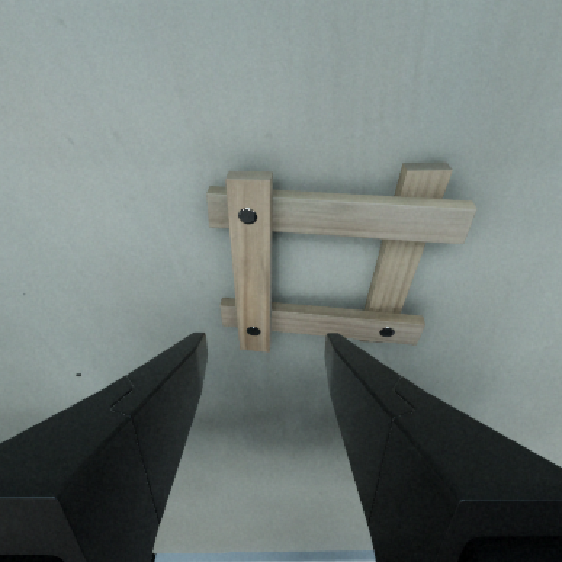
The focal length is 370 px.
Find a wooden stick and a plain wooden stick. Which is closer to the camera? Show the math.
Wooden stick: at (407, 334), depth ≈ 19.9 cm
Plain wooden stick: at (389, 220), depth ≈ 15.3 cm
Depths: 15.3 < 19.9
Closer to the camera: plain wooden stick
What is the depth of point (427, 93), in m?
0.134
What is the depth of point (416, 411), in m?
0.072
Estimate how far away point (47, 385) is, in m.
0.274
